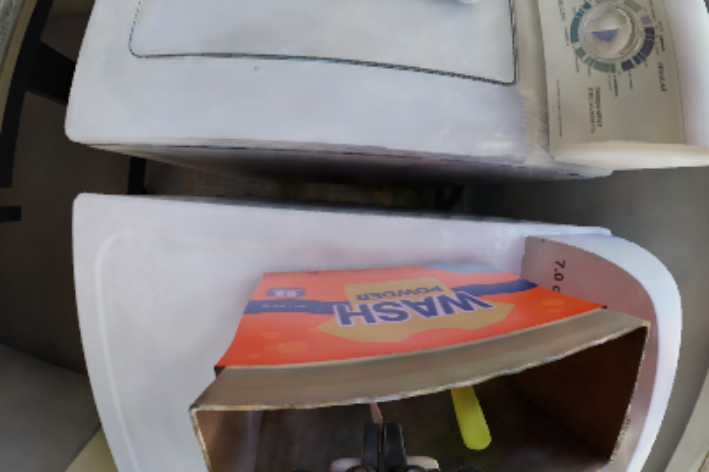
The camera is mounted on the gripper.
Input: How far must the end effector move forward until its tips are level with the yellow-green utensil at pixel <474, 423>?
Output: about 6.2cm
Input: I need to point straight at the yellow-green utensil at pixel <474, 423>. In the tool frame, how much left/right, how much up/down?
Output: right: 6.6cm; down: 3.3cm
